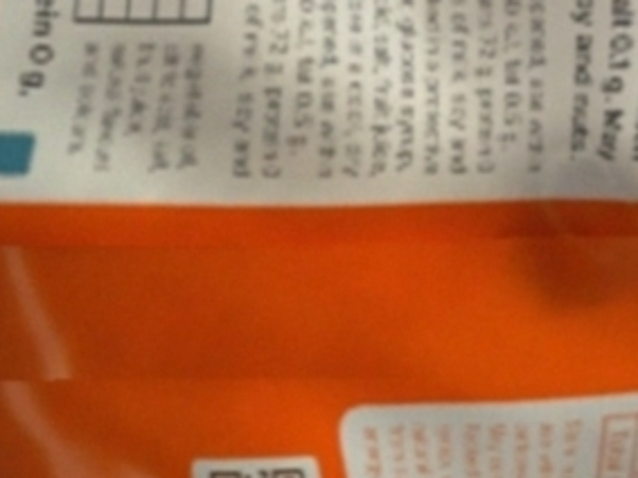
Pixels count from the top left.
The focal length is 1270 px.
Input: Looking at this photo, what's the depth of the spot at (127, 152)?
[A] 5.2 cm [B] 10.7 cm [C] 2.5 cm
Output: [B]
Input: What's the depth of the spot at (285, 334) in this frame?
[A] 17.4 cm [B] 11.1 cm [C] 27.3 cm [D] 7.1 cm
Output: [B]
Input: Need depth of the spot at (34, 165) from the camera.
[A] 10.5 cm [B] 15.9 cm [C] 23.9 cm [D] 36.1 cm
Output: [A]
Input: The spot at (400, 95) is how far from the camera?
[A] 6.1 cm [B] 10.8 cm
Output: [B]
